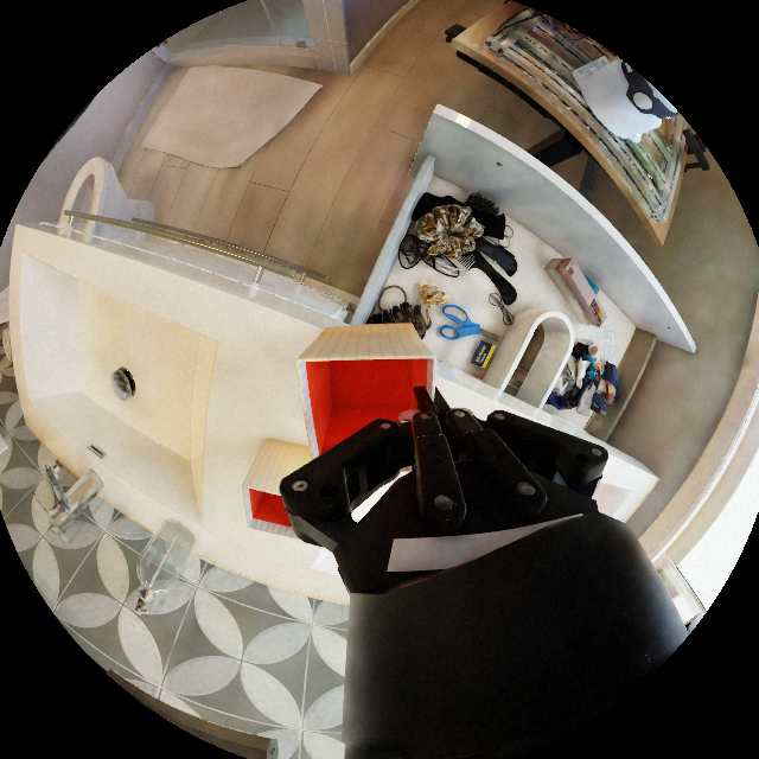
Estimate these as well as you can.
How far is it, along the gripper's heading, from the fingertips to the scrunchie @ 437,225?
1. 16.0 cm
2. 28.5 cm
2
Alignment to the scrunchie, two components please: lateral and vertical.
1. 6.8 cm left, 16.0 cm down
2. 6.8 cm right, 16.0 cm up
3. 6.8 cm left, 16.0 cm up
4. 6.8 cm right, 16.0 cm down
2
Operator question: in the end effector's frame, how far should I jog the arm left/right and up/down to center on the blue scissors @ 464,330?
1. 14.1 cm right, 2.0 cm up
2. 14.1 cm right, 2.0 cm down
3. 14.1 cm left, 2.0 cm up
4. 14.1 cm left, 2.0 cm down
2
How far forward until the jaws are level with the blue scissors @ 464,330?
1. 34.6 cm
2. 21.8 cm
1
